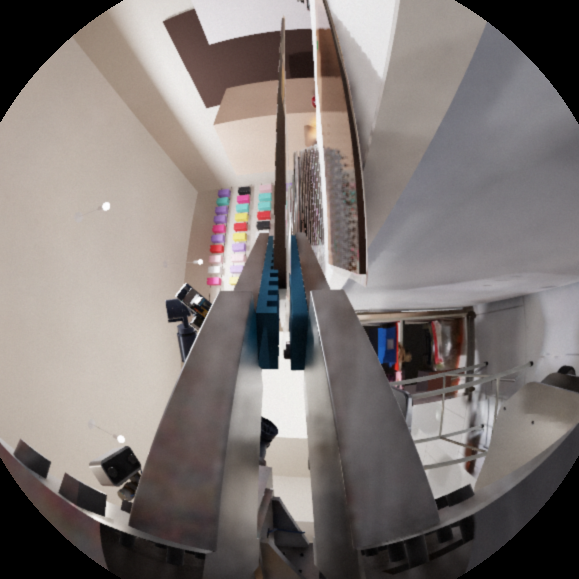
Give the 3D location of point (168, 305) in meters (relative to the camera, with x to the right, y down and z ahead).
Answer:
(-0.382, 0.050, 0.657)

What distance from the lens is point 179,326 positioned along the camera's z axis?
711 millimetres

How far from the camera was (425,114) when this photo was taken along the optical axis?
5.2cm

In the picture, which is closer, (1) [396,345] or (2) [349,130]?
(2) [349,130]

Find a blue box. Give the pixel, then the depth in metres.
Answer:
[389,354], 1.159 metres

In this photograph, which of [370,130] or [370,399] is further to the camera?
[370,130]

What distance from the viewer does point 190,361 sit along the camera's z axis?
0.024 m

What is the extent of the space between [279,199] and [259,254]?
0.017m

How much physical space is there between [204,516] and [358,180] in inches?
4.21

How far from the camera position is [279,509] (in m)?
0.318

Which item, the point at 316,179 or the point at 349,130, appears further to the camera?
the point at 316,179

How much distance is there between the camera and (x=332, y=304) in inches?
1.34

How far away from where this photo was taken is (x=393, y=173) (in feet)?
0.291

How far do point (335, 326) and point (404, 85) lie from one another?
73 mm

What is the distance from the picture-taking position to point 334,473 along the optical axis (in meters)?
0.016

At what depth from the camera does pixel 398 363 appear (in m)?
1.113

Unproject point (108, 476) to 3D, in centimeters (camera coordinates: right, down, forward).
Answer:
(-38.1, 39.4, 25.8)
